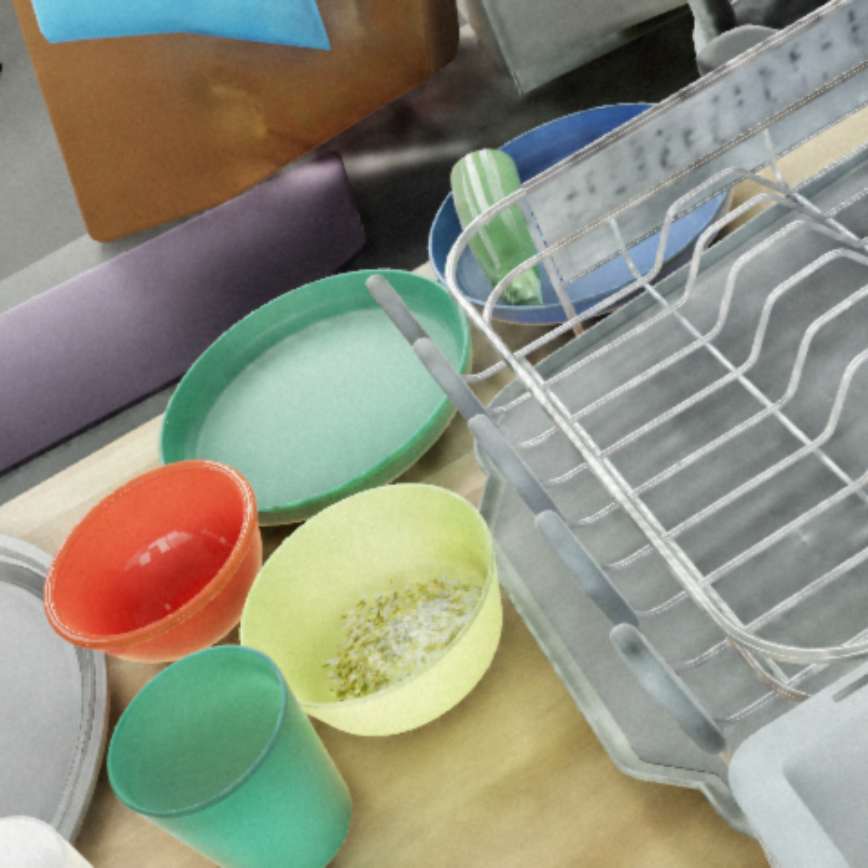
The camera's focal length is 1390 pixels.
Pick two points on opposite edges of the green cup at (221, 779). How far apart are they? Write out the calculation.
Physical size ~ 6.9 cm
Opposite edges: (150, 821), (312, 727)
Apparent size = sqrt((312 - 150)**2 + (821 - 727)**2) = 187 px
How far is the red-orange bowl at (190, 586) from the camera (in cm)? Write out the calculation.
Physical size ~ 10.7 cm
Opposite edges: (52, 560), (262, 560)
Apparent size = 262 - 52 = 210 px
Depth = focal length * physical size / apparent size = 1390 * 10.7 / 210 = 70.8 cm
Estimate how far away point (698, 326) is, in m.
0.682
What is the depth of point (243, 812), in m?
0.518
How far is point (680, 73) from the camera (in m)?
2.352
